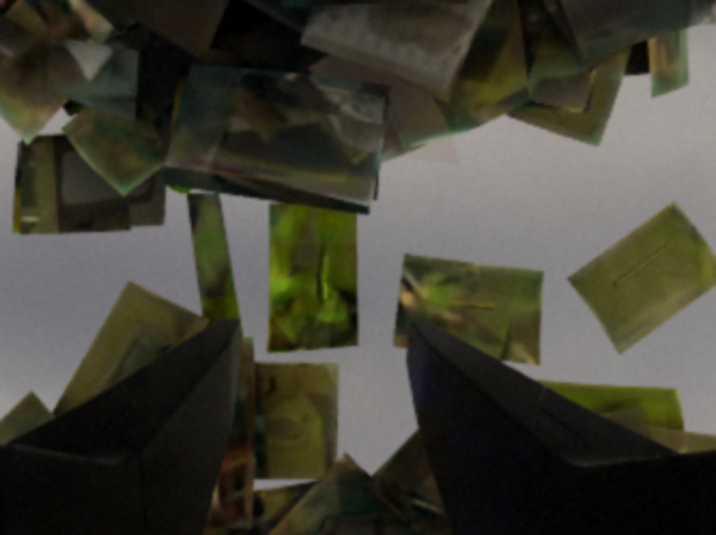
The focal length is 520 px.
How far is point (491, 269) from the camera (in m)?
0.155
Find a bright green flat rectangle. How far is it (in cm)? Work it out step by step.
Pixel: (325, 295)
Edge pixels: (268, 277), (356, 277)
Apparent size = 356 - 268 = 88 px
Real size ≈ 2.6 cm
Distance = focal length · real size / apparent size = 520 · 2.6 / 88 = 15.4 cm
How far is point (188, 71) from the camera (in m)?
0.109
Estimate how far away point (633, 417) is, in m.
0.150
